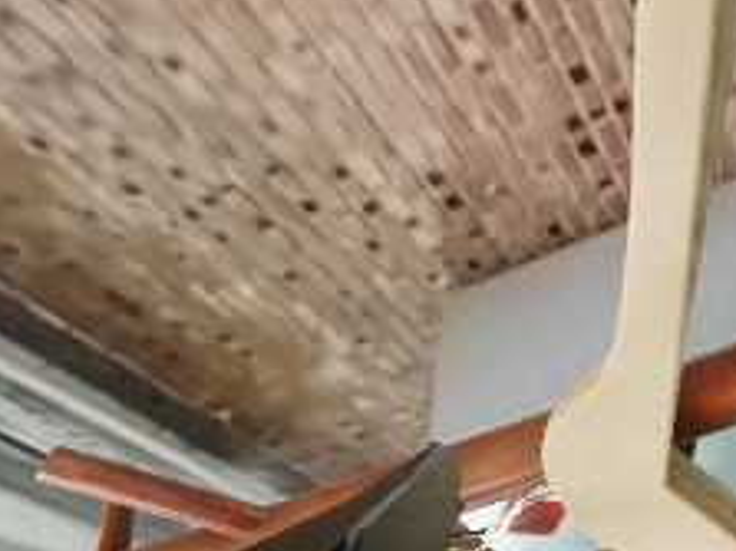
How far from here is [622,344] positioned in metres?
0.21

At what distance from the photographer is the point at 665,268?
0.18 metres

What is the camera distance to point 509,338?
1562 millimetres

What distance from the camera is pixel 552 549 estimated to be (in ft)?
5.14

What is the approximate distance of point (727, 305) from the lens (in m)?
1.21

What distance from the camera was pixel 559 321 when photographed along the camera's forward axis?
1495mm

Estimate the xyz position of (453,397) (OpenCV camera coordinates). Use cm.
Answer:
(21.1, 27.3, 153.9)

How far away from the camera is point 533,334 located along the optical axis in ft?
4.99

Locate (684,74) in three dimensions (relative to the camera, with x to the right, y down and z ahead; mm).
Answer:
(78, -50, 156)

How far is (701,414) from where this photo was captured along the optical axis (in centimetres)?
24.8

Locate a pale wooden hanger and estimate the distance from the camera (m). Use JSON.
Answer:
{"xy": [615, 460], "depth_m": 0.234}
